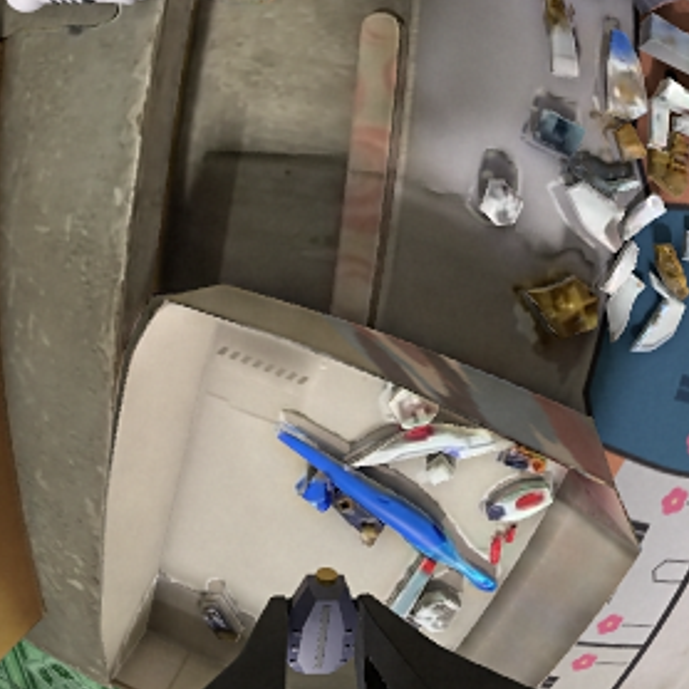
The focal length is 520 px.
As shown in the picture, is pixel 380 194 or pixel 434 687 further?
pixel 380 194

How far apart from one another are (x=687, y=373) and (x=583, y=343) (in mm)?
47

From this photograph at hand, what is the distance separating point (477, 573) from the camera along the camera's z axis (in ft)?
0.634

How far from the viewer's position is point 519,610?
181 millimetres

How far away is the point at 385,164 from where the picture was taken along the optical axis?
0.171 metres

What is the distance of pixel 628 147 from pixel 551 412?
9.3 cm

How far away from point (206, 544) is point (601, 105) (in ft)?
0.795

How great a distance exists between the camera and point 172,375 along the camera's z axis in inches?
7.05

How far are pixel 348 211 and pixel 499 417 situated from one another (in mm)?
86

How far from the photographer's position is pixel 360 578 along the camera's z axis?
0.210 metres

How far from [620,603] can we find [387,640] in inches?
7.06

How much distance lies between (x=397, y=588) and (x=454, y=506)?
0.159 feet

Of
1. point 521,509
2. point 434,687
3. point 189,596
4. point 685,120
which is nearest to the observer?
point 434,687

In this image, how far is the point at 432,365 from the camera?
166 millimetres

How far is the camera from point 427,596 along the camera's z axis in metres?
0.202

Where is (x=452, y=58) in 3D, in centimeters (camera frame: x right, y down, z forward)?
(4.0, -9.8, 15.8)

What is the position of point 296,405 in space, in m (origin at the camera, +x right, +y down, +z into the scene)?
(-0.018, 0.023, 0.196)

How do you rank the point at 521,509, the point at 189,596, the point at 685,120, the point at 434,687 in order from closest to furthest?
the point at 434,687 < the point at 685,120 < the point at 521,509 < the point at 189,596

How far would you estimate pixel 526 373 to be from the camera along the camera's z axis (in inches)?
7.07

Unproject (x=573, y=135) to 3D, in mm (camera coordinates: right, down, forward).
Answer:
(77, -68, 150)

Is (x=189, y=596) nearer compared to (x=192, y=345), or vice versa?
(x=192, y=345)

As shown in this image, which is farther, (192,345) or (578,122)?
(192,345)

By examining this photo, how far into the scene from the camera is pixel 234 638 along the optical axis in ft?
0.734
